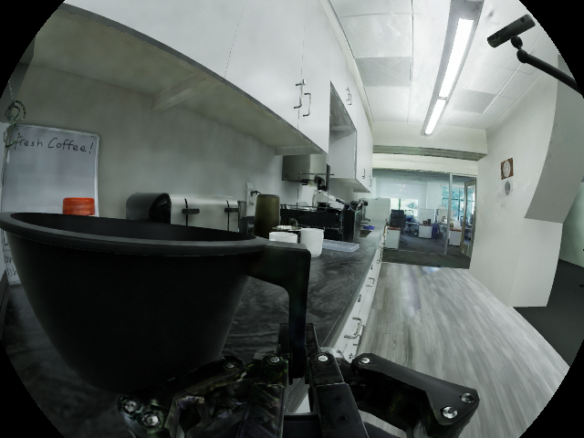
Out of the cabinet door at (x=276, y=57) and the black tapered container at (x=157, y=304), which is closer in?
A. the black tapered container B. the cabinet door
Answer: A. the black tapered container
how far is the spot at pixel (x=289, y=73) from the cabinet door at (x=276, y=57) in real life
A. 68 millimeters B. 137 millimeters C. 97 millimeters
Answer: C. 97 millimeters
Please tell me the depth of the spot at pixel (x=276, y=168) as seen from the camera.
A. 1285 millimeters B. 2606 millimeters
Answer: A. 1285 millimeters
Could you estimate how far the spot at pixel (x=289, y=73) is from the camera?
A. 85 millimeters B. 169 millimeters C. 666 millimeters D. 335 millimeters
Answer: C. 666 millimeters
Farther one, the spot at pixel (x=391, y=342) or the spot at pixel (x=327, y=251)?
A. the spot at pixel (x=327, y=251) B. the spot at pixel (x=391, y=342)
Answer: B. the spot at pixel (x=391, y=342)
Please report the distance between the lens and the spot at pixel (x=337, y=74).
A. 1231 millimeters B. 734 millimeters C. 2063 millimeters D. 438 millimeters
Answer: A. 1231 millimeters
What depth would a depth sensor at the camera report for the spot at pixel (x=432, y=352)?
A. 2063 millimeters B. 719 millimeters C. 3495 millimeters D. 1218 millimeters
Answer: D. 1218 millimeters
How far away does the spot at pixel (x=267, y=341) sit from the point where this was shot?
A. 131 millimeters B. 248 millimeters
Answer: B. 248 millimeters
